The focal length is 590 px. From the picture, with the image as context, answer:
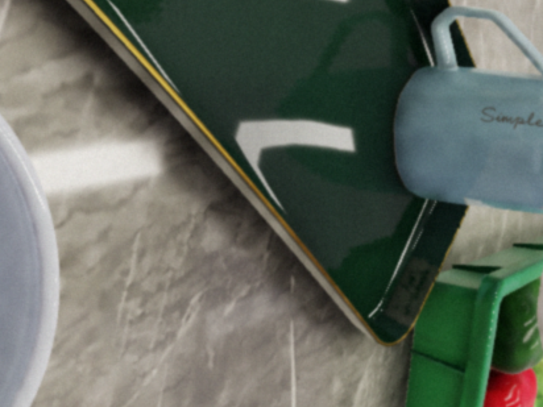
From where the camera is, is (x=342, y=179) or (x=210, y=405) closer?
(x=210, y=405)

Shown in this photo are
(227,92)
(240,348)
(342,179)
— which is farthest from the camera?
(342,179)

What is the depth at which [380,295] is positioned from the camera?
34.2 cm

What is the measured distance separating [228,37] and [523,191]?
0.169m

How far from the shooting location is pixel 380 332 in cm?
32.6

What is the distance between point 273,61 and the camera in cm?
25.8

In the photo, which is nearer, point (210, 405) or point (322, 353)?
point (210, 405)

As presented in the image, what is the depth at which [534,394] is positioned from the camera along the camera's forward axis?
0.428 meters

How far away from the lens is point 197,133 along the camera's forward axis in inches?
8.47

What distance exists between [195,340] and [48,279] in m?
0.156

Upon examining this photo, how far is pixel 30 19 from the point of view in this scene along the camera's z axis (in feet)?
0.592

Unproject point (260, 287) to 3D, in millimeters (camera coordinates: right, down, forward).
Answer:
(-5, 39, 273)

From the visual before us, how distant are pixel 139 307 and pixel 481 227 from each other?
314mm

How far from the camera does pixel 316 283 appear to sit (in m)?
0.303

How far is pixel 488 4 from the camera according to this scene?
419 millimetres

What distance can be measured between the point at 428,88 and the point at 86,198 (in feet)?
0.669

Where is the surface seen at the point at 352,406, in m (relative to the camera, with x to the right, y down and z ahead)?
(0.051, 0.124, 0.344)

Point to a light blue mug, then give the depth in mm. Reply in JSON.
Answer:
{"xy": [443, 135], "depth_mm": 309}
